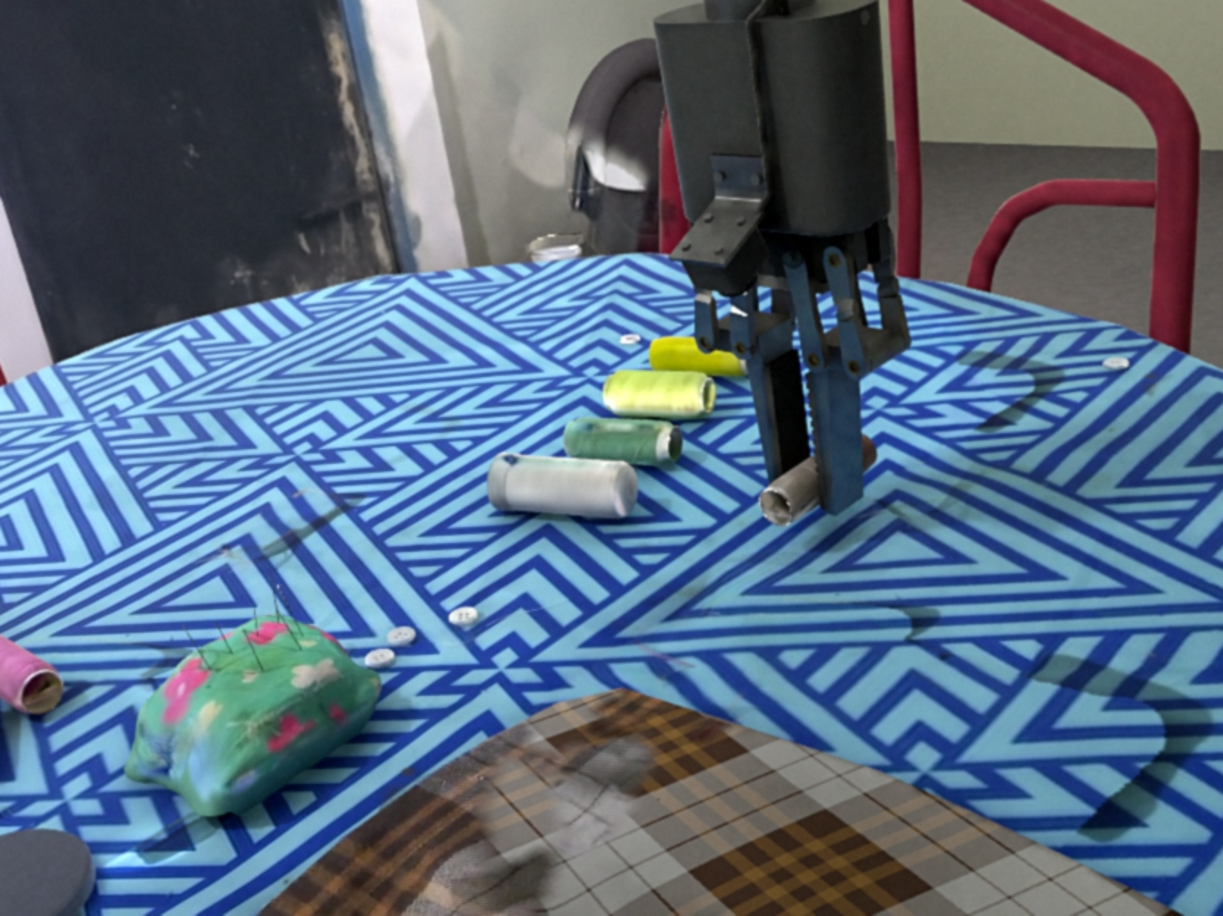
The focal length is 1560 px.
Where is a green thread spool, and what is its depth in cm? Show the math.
Location: (624, 441)
Opposite edges: (563, 438), (682, 444)
Size in the image = √((682 − 563)² + (444 − 438)²) = 119 px
Real size ≈ 5.9 cm
Depth = focal length × real size / size in the image = 1560 × 5.9 / 119 = 77.3 cm
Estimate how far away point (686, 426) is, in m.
0.796
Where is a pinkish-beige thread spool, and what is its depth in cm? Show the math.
Location: (795, 488)
Opposite edges: (764, 515), (816, 480)
Size in the image = √((816 − 764)² + (515 − 480)²) = 63 px
Real size ≈ 2.6 cm
Depth = focal length × real size / size in the image = 1560 × 2.6 / 63 = 64.4 cm
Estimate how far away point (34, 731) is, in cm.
62.9
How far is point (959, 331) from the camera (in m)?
0.851
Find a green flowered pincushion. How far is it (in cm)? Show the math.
Location: (210, 746)
Opposite edges: (146, 783), (341, 646)
Size in the image = √((341 − 146)² + (783 − 646)²) = 238 px
Real size ≈ 8.7 cm
Depth = focal length × real size / size in the image = 1560 × 8.7 / 238 = 57.0 cm
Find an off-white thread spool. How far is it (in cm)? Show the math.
Location: (546, 488)
Opposite edges: (487, 480), (637, 490)
Size in the image = √((637 − 487)² + (490 − 480)²) = 150 px
Real size ≈ 7.0 cm
Depth = focal length × real size / size in the image = 1560 × 7.0 / 150 = 72.8 cm
